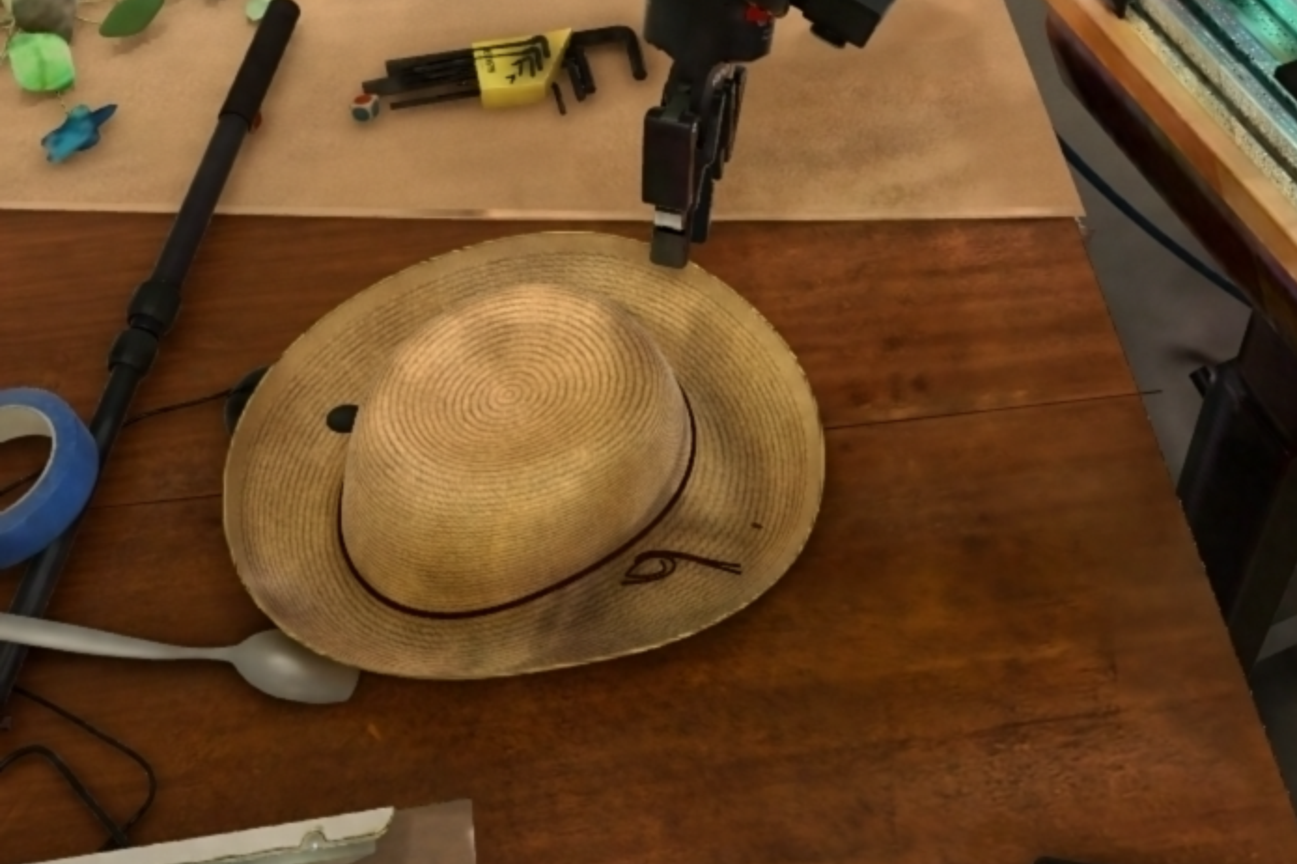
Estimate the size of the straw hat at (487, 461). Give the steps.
Physical size ≈ 33.7 cm
Opposite edges: (222, 515), (813, 396)
Size in pixels = sqrt((813 - 222)^2 + (515 - 396)^2) = 603 px
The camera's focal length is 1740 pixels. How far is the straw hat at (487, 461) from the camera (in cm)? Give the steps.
Depth = focal length * physical size / size in pixels = 1740 * 33.7 / 603 = 97.2 cm
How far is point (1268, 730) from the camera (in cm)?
174.2
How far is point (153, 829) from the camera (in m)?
0.869
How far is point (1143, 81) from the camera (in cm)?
114.4
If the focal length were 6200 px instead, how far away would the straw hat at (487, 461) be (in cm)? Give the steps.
Depth = focal length * physical size / size in pixels = 6200 * 33.7 / 603 = 346.5 cm
